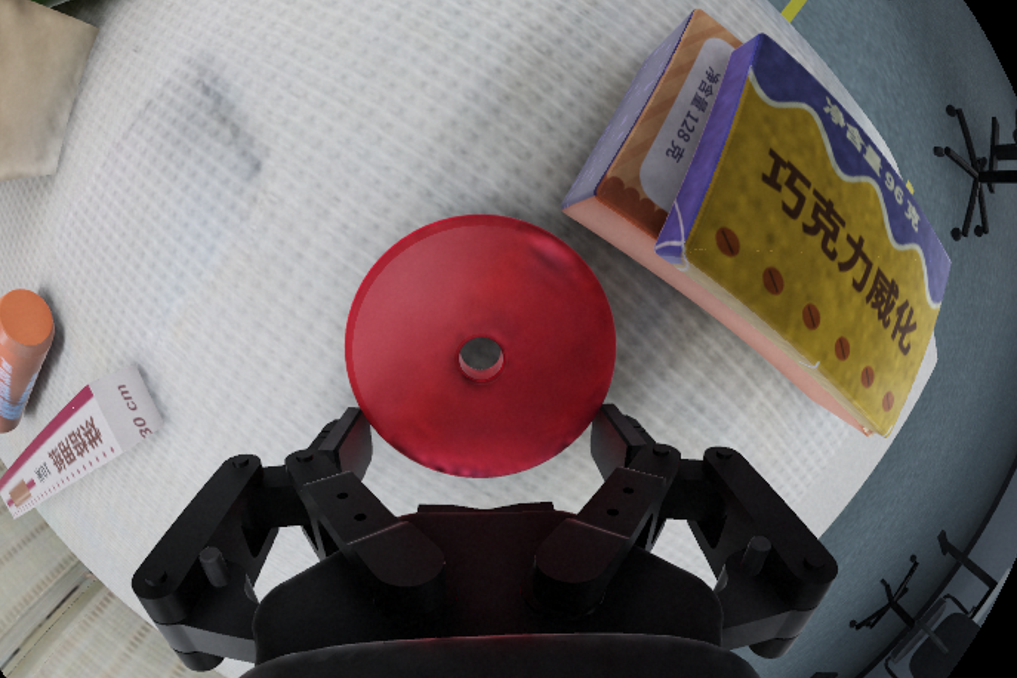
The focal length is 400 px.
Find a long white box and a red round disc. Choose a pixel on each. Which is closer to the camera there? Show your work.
Long white box: at (114, 412), depth ≈ 15.2 cm
Red round disc: at (419, 293), depth ≈ 12.8 cm
Comparison: 12.8 < 15.2
Answer: red round disc
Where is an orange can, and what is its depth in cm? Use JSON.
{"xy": [27, 319], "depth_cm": 14.7}
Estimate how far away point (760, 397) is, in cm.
18.2
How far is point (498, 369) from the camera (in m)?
0.137
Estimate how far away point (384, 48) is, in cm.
14.9
